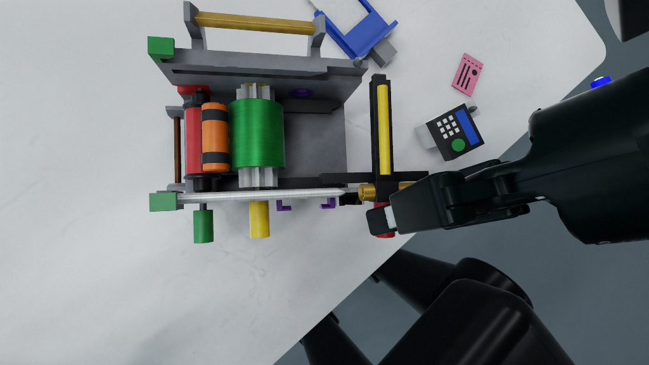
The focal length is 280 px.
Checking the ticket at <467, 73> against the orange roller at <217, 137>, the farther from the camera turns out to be the ticket.
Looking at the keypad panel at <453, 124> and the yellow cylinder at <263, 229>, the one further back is the keypad panel.
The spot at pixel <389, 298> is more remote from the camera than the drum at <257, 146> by 36 in.
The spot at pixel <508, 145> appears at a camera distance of 17 in.
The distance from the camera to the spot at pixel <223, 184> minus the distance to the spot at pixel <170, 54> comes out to 4 in.
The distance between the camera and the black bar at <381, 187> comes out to 9 in.
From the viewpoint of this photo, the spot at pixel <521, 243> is 52 in away.
